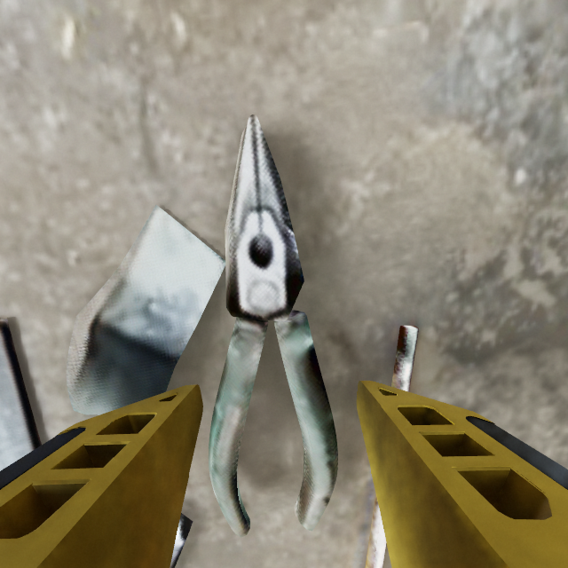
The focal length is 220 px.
<question>Camera-to-point 213,256 range? In centimeters, please. Reply in plain English.</question>
<answer>Close to 8.9 cm.</answer>
<question>Depth to the pliers at 272,256, please. In centimeters, please. Reply in plain English.</question>
<answer>7.7 cm.</answer>
<question>Let me know the depth of point 11,376. In centimeters, please. Reply in plain English.</question>
<answer>The depth is 9.5 cm.</answer>
<question>I'm trying to tell which is farther from the camera, point 461,478 or point 248,256. Reply in plain English.</question>
<answer>point 248,256</answer>
<question>How far apart, point to point, are the pliers at 272,256 and point 213,256? In centimeters, please. Reply in plain English.</question>
<answer>Best guess: 2.7 cm.</answer>
